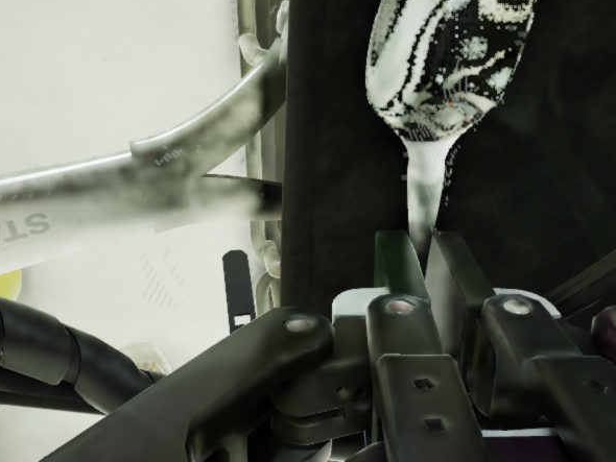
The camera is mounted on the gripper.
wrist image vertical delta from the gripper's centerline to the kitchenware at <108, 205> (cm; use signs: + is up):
1.6
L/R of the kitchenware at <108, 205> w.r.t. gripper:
left
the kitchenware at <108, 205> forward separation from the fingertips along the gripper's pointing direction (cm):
0.5
